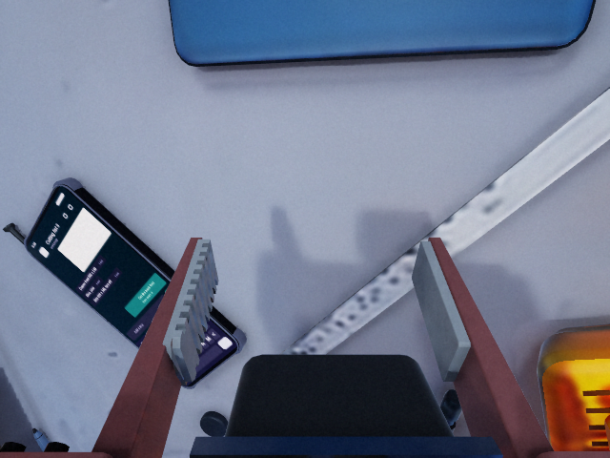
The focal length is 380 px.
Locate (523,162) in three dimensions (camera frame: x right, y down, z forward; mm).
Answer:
(99, -30, 171)

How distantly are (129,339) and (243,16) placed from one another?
0.763 feet

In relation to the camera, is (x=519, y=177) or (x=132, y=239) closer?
(x=519, y=177)

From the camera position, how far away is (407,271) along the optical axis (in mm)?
207

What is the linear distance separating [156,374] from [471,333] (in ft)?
0.255

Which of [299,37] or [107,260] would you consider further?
[107,260]

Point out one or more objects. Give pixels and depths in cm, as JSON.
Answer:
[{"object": "black smartphone", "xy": [73, 231], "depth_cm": 24.9}, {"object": "white ruler", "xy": [512, 189], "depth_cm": 17.6}]

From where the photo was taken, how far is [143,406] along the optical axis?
0.082 meters

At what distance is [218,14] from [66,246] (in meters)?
0.187

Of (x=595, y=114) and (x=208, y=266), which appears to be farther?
(x=595, y=114)

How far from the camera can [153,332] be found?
9.6 centimetres

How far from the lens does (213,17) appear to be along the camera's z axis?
170mm

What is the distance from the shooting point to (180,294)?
106mm

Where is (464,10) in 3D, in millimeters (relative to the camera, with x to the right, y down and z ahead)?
(62, -85, 146)

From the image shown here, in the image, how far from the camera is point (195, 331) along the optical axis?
108 millimetres

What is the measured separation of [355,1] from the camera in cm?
15.4

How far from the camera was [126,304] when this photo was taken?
26.4 centimetres

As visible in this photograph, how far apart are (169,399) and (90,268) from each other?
0.200 m
